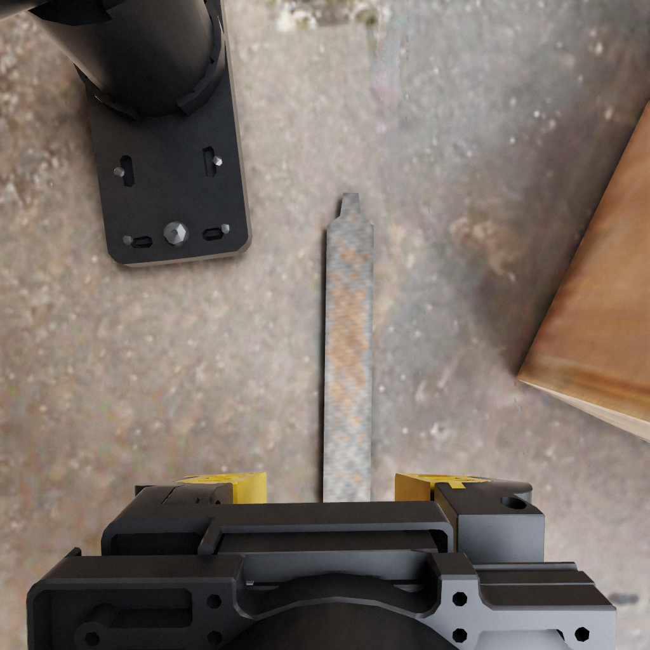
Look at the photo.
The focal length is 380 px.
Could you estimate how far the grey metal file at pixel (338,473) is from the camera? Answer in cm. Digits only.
20.1
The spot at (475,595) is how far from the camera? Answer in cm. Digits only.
6.2
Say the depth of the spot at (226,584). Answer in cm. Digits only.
6.2
